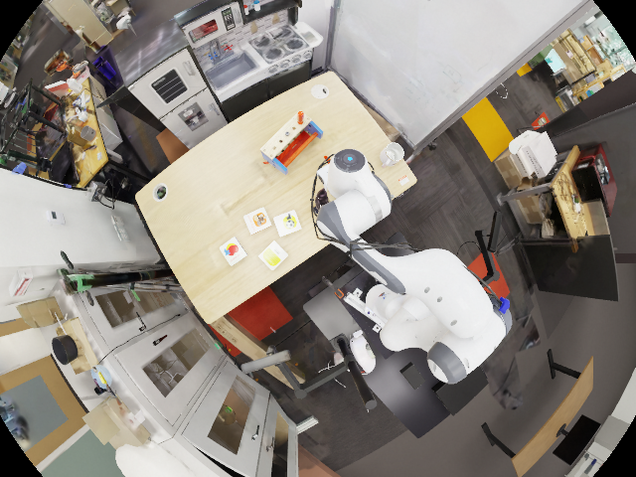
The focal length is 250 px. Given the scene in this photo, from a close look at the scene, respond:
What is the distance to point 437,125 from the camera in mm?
1399

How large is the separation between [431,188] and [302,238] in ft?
4.781

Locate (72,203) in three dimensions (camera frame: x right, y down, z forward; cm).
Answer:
(-140.1, -20.1, 92.8)

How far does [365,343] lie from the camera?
106.3cm

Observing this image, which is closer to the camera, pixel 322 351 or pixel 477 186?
pixel 322 351

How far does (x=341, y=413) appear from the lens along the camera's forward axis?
184.2 cm

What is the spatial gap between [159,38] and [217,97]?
18.90 inches

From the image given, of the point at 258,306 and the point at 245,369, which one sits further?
the point at 258,306

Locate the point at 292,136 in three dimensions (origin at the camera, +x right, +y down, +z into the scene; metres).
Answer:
(-0.105, -0.422, 0.979)

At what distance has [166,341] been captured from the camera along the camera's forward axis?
4.018 feet

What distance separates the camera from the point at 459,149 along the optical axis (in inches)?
80.51

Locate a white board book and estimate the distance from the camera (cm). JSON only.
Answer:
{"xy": [255, 219], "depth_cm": 106.2}

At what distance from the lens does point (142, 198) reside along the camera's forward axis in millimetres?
1028

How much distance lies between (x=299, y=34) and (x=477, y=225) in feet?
6.943

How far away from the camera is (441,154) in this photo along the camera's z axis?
6.636 feet

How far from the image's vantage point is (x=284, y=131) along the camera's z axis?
97.7 centimetres

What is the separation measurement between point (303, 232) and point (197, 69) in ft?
2.842

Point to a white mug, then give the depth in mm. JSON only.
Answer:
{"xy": [386, 157], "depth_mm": 1060}

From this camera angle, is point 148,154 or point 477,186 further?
point 477,186
